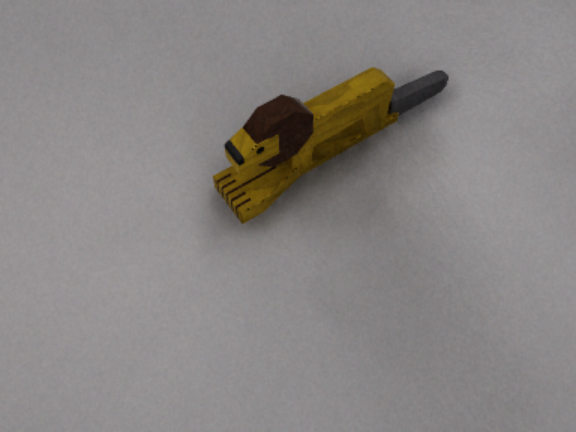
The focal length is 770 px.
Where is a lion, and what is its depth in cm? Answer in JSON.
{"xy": [266, 170], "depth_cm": 25.6}
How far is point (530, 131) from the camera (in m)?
0.267
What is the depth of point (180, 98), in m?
0.284
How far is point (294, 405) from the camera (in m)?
0.221
